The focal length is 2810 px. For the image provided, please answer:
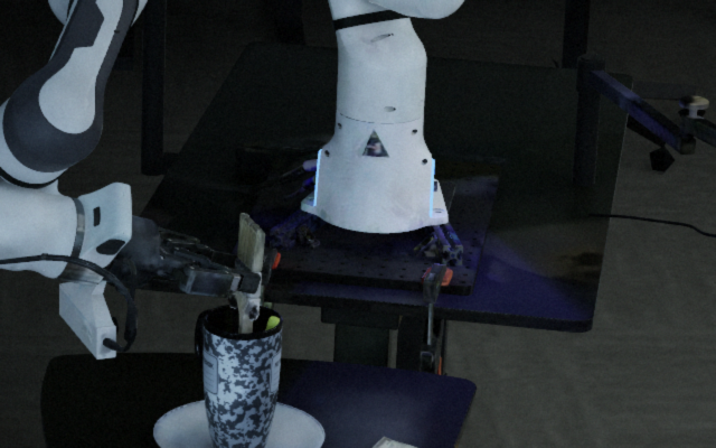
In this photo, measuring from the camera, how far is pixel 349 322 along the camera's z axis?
137.10 inches

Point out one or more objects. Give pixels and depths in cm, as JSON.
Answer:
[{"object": "paint brush", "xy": [247, 233], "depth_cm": 305.0}]

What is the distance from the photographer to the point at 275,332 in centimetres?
305.8

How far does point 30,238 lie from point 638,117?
1015mm

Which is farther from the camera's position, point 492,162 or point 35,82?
point 492,162

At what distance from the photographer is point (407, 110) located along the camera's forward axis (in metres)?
3.472

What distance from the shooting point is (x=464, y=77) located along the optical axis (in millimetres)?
4251

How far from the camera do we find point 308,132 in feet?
13.036

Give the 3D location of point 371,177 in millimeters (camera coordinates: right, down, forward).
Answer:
(17, -58, 3488)

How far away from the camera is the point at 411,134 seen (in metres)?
3.489

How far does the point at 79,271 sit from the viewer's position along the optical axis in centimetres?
294.0

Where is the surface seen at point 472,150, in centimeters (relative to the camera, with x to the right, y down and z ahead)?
(16.1, -10.3, 393.6)

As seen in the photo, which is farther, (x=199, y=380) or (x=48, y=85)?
(x=199, y=380)

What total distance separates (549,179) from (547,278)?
36.8cm

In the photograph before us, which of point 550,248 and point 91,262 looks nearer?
point 91,262

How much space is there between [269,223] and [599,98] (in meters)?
0.508

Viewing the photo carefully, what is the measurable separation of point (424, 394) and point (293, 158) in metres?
0.577

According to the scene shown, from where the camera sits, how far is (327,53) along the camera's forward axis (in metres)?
4.334
